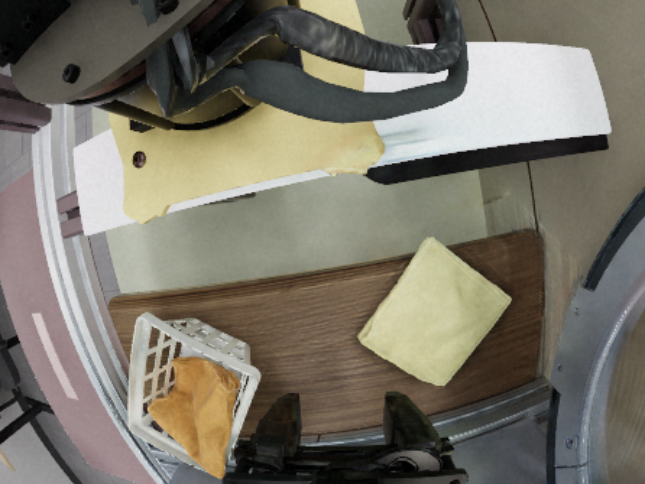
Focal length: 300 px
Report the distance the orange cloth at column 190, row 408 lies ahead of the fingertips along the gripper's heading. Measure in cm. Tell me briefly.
7.9cm more.
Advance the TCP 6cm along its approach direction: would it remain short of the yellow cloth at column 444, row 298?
Yes
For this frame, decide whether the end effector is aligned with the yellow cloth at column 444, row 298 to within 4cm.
No
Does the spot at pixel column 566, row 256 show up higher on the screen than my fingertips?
Yes.
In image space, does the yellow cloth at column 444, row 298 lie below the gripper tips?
No.
